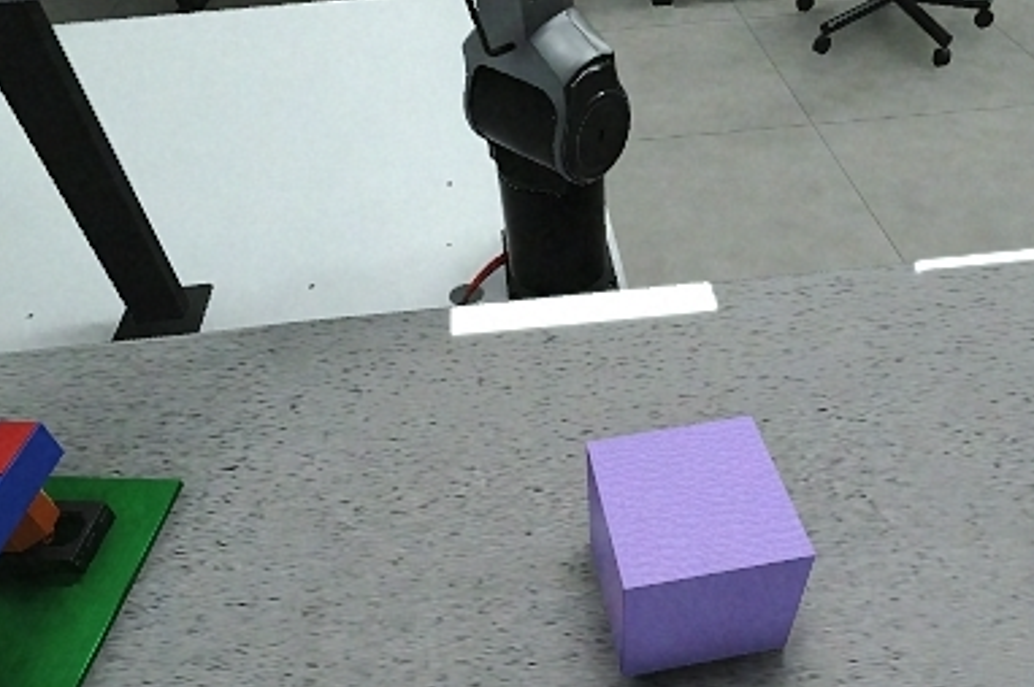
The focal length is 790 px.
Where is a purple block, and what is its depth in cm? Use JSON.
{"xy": [694, 515], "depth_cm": 24.6}
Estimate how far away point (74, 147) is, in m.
0.47
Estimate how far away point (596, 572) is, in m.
0.30
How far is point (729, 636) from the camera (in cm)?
26.4
